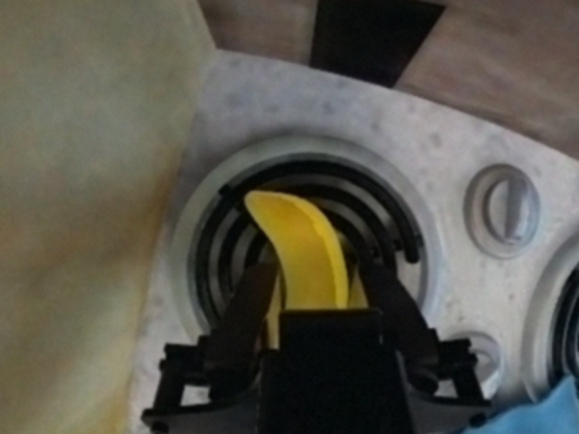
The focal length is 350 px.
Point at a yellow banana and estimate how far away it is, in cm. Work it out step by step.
Position in the image: (322, 265)
Endpoints: (279, 257), (335, 235)
Size in pixels = sqrt((335 - 279)**2 + (257 - 235)**2) = 60 px
Actual size ~ 2.3 cm
Depth = focal length * actual size / size in pixels = 350 * 2.3 / 60 = 13.4 cm
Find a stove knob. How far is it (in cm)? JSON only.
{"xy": [507, 201], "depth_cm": 16.2}
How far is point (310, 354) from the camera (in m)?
0.06
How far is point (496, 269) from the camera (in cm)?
17.1
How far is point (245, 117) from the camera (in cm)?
17.6
